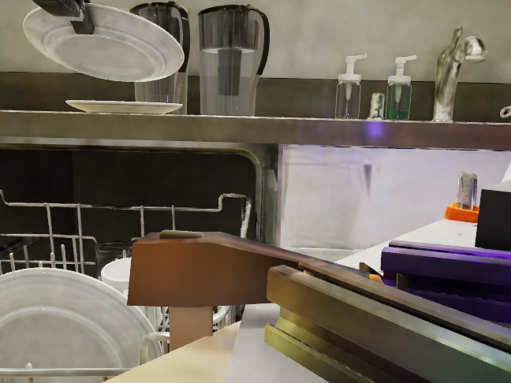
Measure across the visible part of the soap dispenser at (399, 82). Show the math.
Actual size ≈ 16.2 cm
Edge pixels: (395, 119), (403, 57)
Size in the image = sqrt((403 - 395)^2 + (119 - 57)^2) = 63 px
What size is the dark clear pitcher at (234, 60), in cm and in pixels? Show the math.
Actual size ≈ 24.3 cm
Edge pixels: (233, 10), (236, 115)
Size in the image = sqrt((236 - 233)^2 + (115 - 10)^2) = 105 px
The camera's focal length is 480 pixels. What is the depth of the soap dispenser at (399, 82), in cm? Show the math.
Distance from the camera = focal length * actual size / size in the image = 480 * 16.2 / 63 = 123.4 cm
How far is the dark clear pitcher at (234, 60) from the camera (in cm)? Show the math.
Distance from the camera = focal length * actual size / size in the image = 480 * 24.3 / 105 = 111.1 cm
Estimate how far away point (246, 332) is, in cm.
18.2
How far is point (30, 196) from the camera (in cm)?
113.4
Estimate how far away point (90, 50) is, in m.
0.620
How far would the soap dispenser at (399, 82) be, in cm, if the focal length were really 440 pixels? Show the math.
Distance from the camera = focal length * actual size / size in the image = 440 * 16.2 / 63 = 113.1 cm
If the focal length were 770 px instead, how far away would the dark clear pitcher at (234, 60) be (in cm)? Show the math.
Distance from the camera = focal length * actual size / size in the image = 770 * 24.3 / 105 = 178.2 cm
